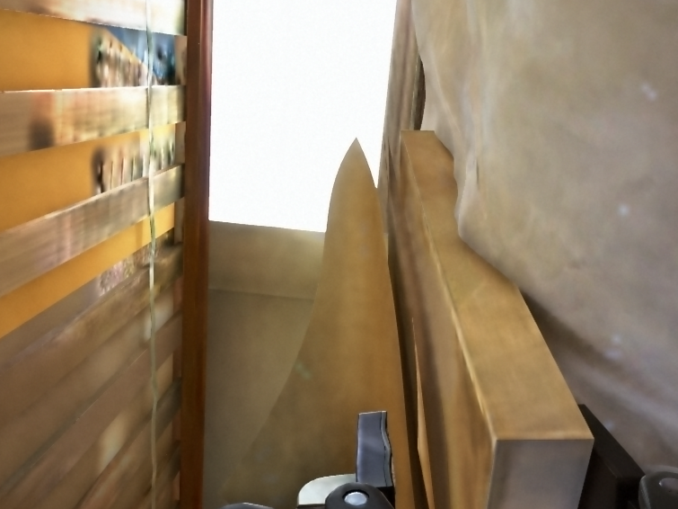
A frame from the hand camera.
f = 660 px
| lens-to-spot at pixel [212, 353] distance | 147.4 centimeters |
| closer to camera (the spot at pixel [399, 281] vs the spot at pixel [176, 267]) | the spot at pixel [399, 281] |
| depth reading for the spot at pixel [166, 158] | 125.5 centimeters |
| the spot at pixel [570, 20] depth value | 13.4 centimeters |
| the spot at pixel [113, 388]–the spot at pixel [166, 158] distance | 43.1 centimeters |
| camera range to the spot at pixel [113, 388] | 109.3 centimeters |
